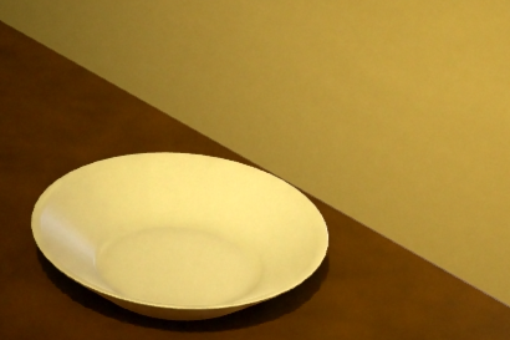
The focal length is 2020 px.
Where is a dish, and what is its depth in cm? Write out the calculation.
Position in the image: (220, 265)
Edges: (33, 236), (328, 236)
Apparent size = 328 - 33 = 295 px
Physical size: about 17.5 cm
Depth = focal length * physical size / apparent size = 2020 * 17.5 / 295 = 119.8 cm
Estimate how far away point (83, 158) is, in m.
1.33
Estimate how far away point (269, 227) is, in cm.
124.7
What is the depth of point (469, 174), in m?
1.31
